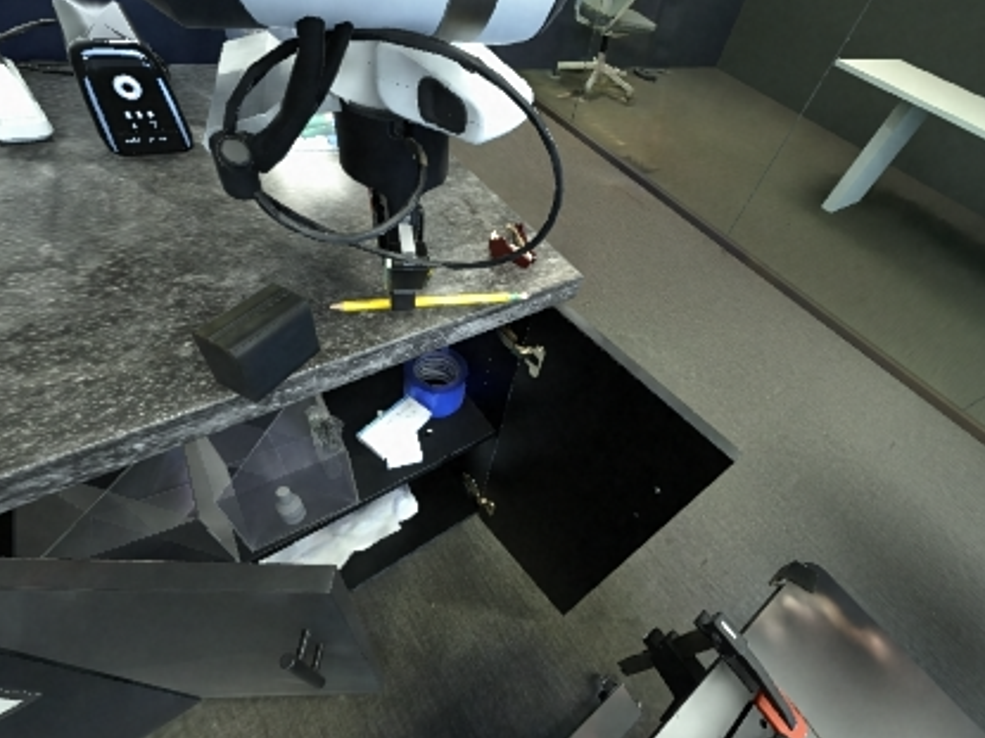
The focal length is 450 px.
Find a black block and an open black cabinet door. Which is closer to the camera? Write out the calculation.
Black block: pixel (267, 331), depth ≈ 32.6 cm
Open black cabinet door: pixel (573, 506), depth ≈ 75.6 cm
Depths: 32.6 < 75.6
Closer to the camera: black block
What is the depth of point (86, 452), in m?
0.31
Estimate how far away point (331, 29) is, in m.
0.17
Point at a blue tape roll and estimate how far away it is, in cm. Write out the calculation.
Location: (435, 364)
Opposite edges: (404, 382), (465, 382)
Size in the image = 465 − 404 = 61 px
True size ≈ 10.3 cm
Distance = focal length × true size ÷ size in the image = 450 × 10.3 ÷ 61 = 76.0 cm
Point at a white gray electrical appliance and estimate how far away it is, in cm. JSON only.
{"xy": [13, 105], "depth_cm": 44.7}
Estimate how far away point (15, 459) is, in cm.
29.0
